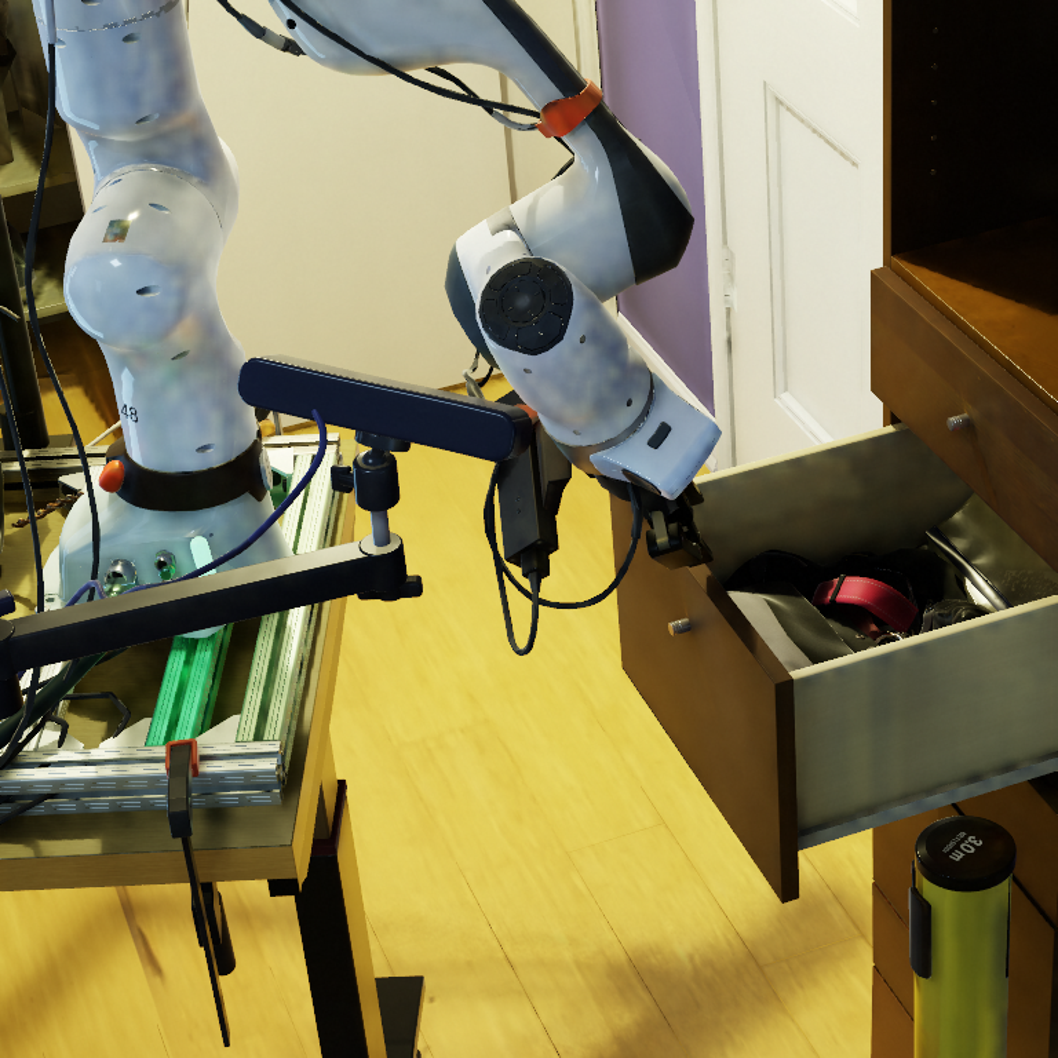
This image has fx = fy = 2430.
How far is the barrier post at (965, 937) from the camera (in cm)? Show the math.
True size ≈ 6.6 cm
Edges: (909, 935), (1009, 940)
Size in pixels = sqrt((1009 - 909)^2 + (940 - 935)^2) = 100 px
Depth = focal length * true size / size in pixels = 2430 * 6.6 / 100 = 160.4 cm
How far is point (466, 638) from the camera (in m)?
3.571
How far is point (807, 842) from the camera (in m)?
1.957
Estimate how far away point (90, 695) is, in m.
2.001
